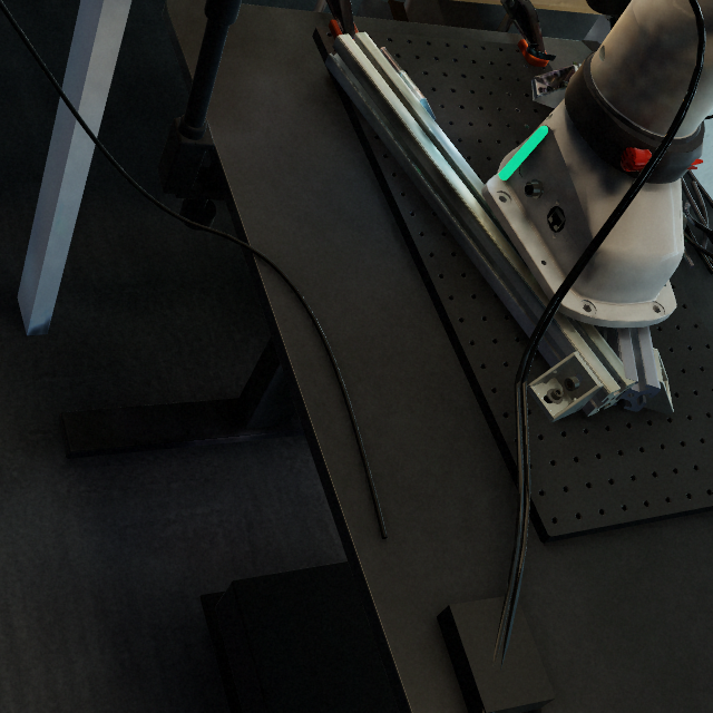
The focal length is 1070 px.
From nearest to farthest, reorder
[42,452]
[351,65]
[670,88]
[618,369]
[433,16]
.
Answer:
[670,88] → [618,369] → [351,65] → [42,452] → [433,16]

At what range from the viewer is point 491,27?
77.89 inches

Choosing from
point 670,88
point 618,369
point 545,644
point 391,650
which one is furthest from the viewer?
point 618,369

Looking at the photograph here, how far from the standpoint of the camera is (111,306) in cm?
177.5

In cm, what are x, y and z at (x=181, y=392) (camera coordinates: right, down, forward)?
(-28.3, 5.8, 172.7)

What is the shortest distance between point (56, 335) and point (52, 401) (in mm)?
124

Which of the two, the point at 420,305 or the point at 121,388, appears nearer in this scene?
the point at 420,305

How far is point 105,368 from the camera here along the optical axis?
5.580ft

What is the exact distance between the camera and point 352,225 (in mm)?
1011

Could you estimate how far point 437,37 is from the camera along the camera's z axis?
4.033 feet

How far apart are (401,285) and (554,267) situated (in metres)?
0.139

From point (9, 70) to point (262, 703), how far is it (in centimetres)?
128.0

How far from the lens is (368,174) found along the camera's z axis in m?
1.063

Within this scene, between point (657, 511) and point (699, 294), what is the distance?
0.320 m

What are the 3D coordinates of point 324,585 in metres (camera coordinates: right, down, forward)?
(-0.044, 0.316, 1.480)

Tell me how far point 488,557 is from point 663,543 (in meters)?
0.178

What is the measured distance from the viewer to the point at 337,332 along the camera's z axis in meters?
0.925

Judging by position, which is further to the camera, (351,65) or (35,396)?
(35,396)

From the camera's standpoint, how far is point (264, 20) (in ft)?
3.762

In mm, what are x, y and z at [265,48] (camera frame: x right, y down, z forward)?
(-95, -321, 1119)

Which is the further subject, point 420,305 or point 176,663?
point 176,663

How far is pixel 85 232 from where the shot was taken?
6.056 ft

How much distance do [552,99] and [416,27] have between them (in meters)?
0.180
